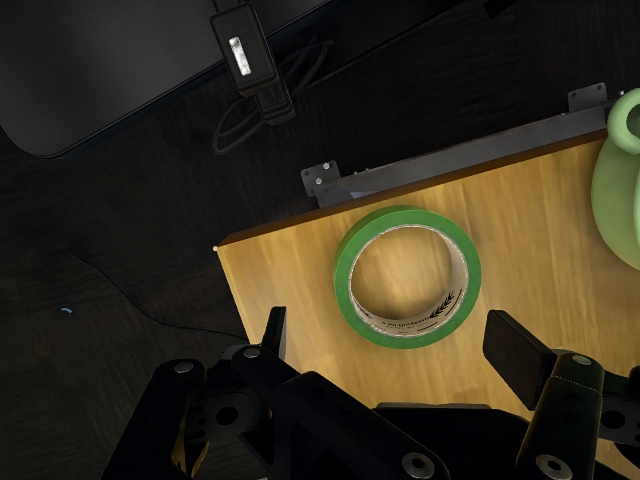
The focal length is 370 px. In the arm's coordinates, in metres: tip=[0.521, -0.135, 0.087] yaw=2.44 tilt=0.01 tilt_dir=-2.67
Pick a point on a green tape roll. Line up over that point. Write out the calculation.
Green tape roll: pixel (454, 296)
Going straight down, the gripper lands at: (356, 256)
Error right in the picture ≈ 0.068 m
Error up in the picture ≈ -0.023 m
Picture right, in the arm's axes = (cos(yaw), sin(yaw)) = (cos(2.44), sin(2.44)) = (-0.764, 0.645)
Picture up, in the arm's axes = (-sin(yaw), cos(yaw)) = (-0.645, -0.764)
Move = error right × picture right + error up × picture up = 0.068 × (-0.764, 0.645) + (-0.023) × (-0.645, -0.764) = (-0.037, 0.061) m
New position = tip + move = (0.521, -0.135) + (-0.037, 0.061) = (0.484, -0.074) m
Distance to move = √((-0.037)² + 0.061²) = 0.071 m
Lined up already (within 0.02 m)? 0.071 ≥ 0.02, so no
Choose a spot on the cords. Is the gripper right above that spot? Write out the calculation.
Cords: pixel (223, 151)
Going straight down, the gripper lands at: (356, 256)
Error right in the picture ≈ -0.109 m
Error up in the picture ≈ 0.070 m
Picture right, in the arm's axes = (cos(yaw), sin(yaw)) = (cos(2.44), sin(2.44)) = (-0.764, 0.645)
Picture up, in the arm's axes = (-sin(yaw), cos(yaw)) = (-0.645, -0.764)
Move = error right × picture right + error up × picture up = -0.109 × (-0.764, 0.645) + 0.070 × (-0.645, -0.764) = (0.038, -0.124) m
New position = tip + move = (0.521, -0.135) + (0.038, -0.124) = (0.559, -0.259) m
Distance to move = √(0.038² + (-0.124)²) = 0.130 m
Lined up (within 0.02 m)? 0.130 ≥ 0.02, so no
